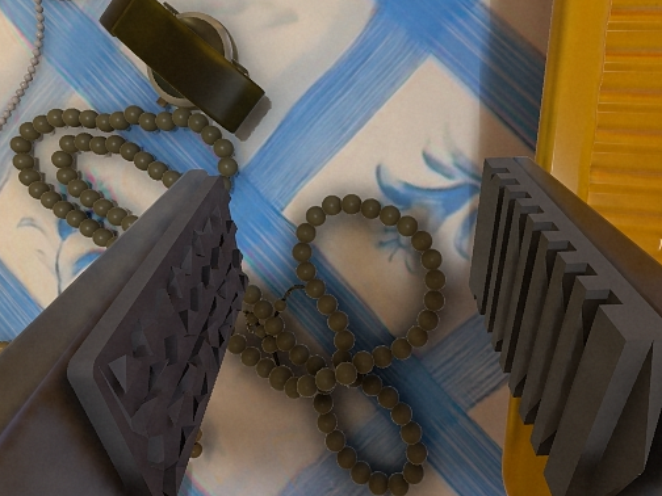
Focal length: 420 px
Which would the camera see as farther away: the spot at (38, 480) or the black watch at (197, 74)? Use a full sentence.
Depth comparison of the spot at (38, 480) and the black watch at (197, 74): the farther is the black watch at (197, 74).
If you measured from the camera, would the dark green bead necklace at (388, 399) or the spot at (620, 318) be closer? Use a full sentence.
Comparing how far the dark green bead necklace at (388, 399) and the spot at (620, 318) are from the camera, the nearer is the spot at (620, 318).
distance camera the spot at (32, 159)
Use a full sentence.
The range from the camera to the spot at (32, 159) is 210 millimetres.
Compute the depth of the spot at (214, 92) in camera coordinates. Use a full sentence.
The estimated depth of the spot at (214, 92) from the camera is 162 millimetres.
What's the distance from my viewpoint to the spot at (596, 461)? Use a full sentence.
The spot at (596, 461) has a depth from the camera of 38 millimetres.
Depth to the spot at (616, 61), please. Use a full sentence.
The spot at (616, 61) lies at roughly 146 millimetres from the camera.
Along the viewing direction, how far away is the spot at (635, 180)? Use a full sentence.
The depth at the spot at (635, 180) is 147 millimetres.
